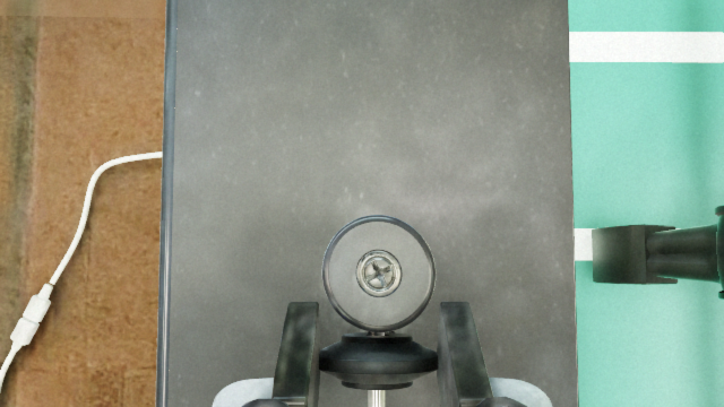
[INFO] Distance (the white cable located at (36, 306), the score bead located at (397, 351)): 98 centimetres
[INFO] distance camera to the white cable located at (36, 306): 102 centimetres
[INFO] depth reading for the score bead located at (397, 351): 17 centimetres
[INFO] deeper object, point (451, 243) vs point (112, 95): Point (112, 95)
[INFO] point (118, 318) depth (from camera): 104 centimetres
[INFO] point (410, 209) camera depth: 20 centimetres
